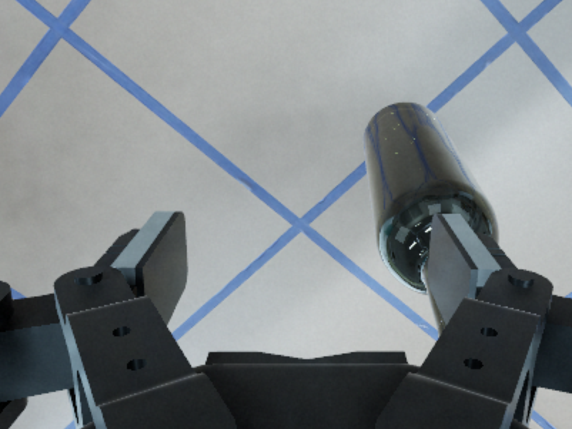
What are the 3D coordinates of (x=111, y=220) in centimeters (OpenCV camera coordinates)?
(-15.0, 0.4, 50.8)

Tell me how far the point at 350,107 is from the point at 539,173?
0.174m

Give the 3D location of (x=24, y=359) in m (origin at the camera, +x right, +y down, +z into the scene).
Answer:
(-0.046, 0.026, 0.107)

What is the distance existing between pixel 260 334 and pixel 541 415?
0.321 metres

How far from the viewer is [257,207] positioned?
0.493 m

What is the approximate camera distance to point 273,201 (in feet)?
1.606

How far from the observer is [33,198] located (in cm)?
50.2

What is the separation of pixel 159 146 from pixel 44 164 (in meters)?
0.098

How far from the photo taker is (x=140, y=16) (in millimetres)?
419

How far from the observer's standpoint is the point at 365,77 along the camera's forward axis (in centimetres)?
43.0

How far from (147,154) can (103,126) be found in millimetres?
41

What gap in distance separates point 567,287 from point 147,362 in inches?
20.80

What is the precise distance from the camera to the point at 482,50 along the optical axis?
1.357 feet

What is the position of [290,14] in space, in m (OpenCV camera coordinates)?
(0.004, -0.149, 0.411)

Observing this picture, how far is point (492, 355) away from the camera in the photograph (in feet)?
0.249

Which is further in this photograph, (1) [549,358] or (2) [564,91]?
(2) [564,91]

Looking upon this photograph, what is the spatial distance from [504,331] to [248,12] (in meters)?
0.375

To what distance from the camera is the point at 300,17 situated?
0.411 metres

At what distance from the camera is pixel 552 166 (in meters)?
0.457
